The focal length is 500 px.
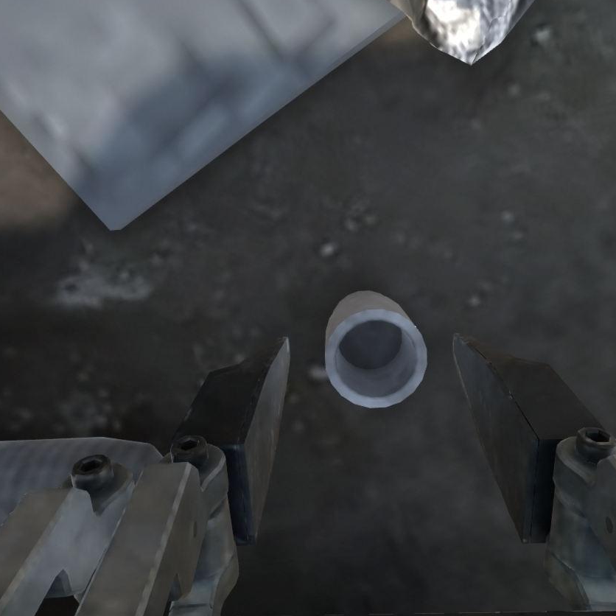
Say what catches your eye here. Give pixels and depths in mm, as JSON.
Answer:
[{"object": "short grey hollow cylinder", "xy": [363, 365], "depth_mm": 154}]

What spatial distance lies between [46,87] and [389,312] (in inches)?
4.95

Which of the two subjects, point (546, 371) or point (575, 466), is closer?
point (575, 466)

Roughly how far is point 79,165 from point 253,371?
0.10 meters

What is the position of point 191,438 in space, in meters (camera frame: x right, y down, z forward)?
(-0.017, 0.019, 0.077)

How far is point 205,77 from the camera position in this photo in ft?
0.49

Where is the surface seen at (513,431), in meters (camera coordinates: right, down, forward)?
(0.036, 0.021, 0.087)

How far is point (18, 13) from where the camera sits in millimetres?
151

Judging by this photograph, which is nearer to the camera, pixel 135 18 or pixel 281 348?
pixel 281 348

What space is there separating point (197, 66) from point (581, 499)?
0.15 metres

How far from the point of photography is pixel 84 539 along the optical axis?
0.06 meters

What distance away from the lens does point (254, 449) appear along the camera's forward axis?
3.52 inches

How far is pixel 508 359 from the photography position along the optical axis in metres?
0.10

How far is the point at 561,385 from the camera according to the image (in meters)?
0.09

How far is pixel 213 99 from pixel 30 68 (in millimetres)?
57

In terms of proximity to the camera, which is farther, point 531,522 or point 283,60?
point 283,60

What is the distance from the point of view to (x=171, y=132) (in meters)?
0.15

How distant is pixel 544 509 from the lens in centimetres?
8.2
